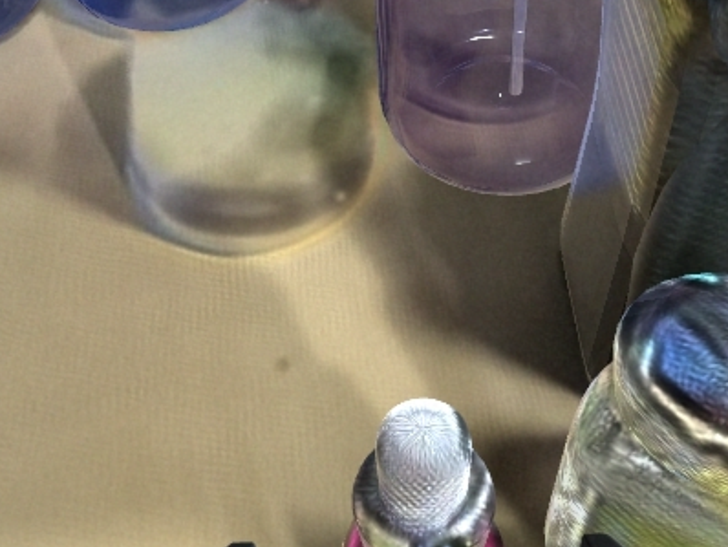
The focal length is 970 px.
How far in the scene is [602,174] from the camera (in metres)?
0.21

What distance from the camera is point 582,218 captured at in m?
0.23

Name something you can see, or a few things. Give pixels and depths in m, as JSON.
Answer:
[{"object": "small pink bottle", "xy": [428, 529], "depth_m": 0.145}]

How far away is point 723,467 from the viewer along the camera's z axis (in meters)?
0.14

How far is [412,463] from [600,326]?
0.321 ft

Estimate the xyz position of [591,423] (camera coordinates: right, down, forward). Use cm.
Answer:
(4.0, 2.6, 17.0)

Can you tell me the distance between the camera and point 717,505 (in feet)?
0.51

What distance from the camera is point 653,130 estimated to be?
0.532ft

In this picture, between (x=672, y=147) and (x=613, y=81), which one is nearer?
(x=672, y=147)

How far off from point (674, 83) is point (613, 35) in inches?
1.49

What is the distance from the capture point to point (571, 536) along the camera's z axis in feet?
0.62

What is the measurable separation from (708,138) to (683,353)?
1.44 inches

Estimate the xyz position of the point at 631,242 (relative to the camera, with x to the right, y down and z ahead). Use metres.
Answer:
(0.052, -0.006, 0.189)

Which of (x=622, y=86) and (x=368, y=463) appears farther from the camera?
(x=622, y=86)

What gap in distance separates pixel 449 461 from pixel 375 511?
0.90 inches

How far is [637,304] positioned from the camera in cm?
15.1

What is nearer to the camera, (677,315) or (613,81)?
(677,315)

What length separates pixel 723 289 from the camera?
14.4 centimetres
